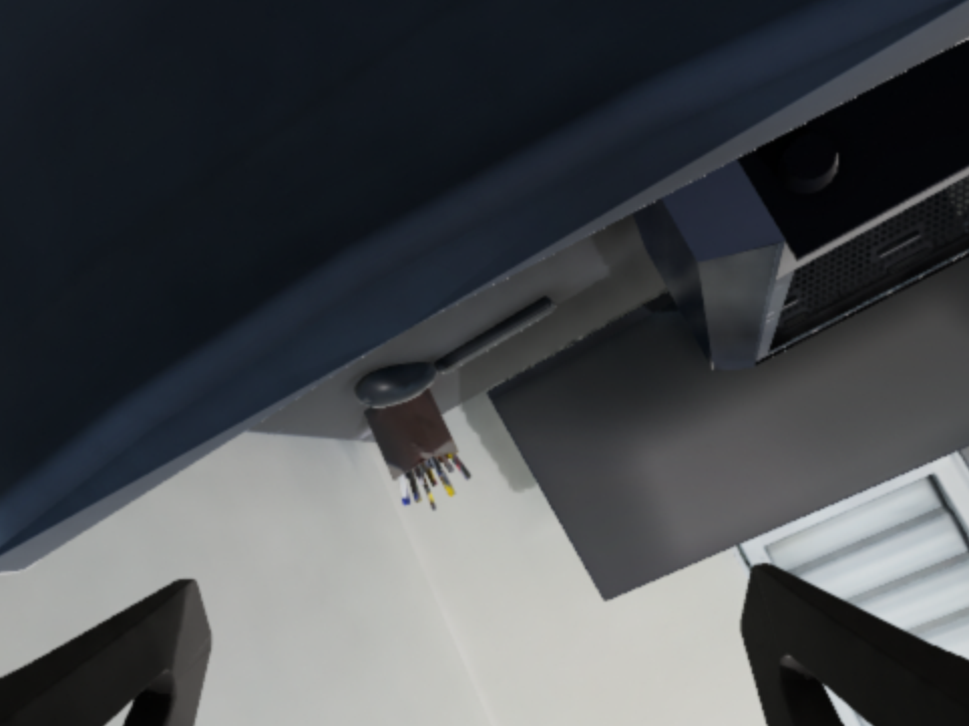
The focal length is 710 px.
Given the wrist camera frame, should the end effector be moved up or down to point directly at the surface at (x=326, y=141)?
Up
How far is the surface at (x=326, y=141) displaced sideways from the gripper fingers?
Left 0.054 m
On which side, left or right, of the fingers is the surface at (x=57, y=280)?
Left
